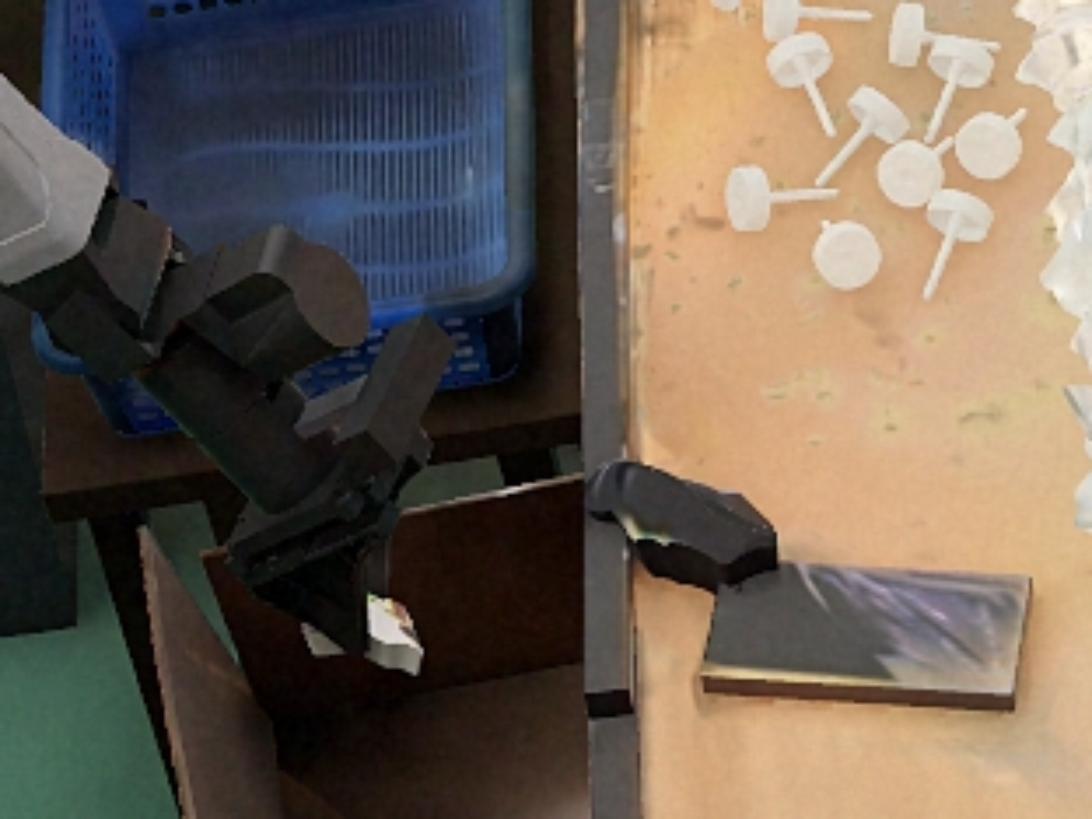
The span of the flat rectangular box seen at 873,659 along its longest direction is 0.16 meters.
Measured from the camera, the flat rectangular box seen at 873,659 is 4.06 meters away.
